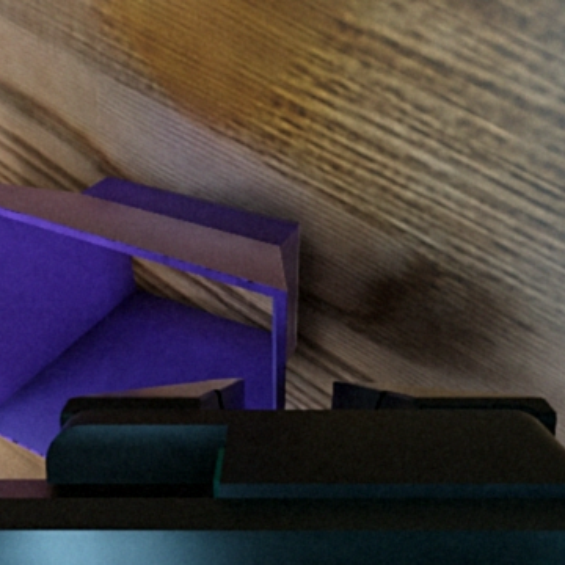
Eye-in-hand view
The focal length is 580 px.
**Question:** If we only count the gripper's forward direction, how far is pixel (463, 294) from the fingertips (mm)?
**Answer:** 26

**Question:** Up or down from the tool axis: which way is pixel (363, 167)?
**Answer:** up

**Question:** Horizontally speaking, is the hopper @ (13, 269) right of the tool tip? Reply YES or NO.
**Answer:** NO.

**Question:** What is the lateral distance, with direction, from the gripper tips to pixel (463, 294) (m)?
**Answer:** right by 0.056

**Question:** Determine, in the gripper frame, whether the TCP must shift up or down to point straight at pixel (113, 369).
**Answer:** down

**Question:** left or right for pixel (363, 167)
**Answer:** right

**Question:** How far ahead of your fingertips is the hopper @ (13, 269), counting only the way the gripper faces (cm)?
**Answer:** 5.3

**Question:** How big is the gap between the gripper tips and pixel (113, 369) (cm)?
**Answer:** 9.5

